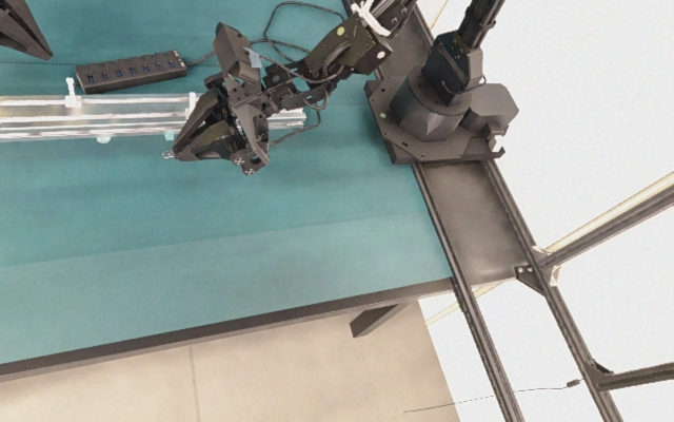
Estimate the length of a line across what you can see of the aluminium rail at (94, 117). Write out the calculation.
True size ≈ 6.5 cm
Endpoints: (94, 95), (95, 138)
Size in the image = √((95 − 94)² + (138 − 95)²) = 43 px
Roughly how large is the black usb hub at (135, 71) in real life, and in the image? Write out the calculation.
True size ≈ 16.7 cm
Endpoints: (79, 81), (186, 63)
Size in the image = √((186 − 79)² + (81 − 63)²) = 109 px
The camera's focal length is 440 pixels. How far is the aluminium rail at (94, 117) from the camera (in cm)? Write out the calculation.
Depth = focal length × true size / size in the image = 440 × 6.5 / 43 = 66.5 cm
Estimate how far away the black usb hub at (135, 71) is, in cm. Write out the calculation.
Depth = focal length × true size / size in the image = 440 × 16.7 / 109 = 67.4 cm
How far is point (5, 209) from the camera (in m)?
0.57
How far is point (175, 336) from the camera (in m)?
0.56
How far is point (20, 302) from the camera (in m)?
0.52
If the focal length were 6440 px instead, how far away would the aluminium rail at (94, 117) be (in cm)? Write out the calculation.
Depth = focal length × true size / size in the image = 6440 × 6.5 / 43 = 973.5 cm
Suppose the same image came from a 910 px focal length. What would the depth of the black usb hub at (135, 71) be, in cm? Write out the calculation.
Depth = focal length × true size / size in the image = 910 × 16.7 / 109 = 139.4 cm
